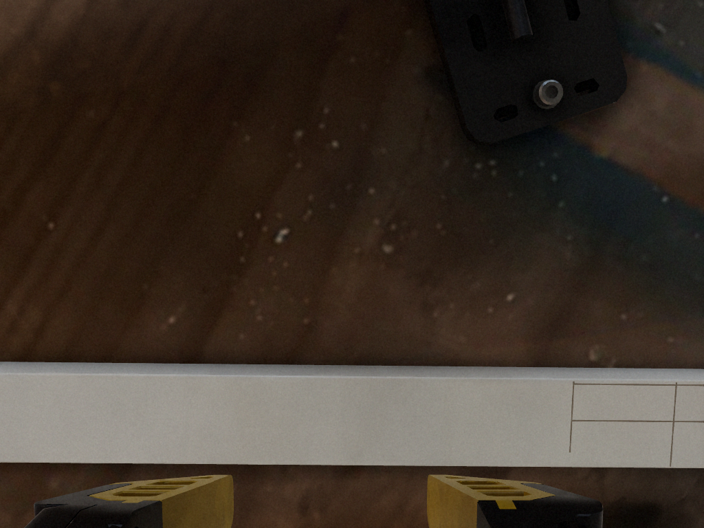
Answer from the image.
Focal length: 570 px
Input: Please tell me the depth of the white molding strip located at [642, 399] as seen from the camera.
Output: Estimated at 24.8 cm.
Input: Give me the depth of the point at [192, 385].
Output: Depth: 24.5 cm.
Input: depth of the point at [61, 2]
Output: Estimated at 24.5 cm.
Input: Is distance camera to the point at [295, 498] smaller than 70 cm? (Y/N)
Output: Y
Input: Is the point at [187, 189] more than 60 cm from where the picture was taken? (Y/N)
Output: N
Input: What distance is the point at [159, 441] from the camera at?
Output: I'd say 24.7 cm.
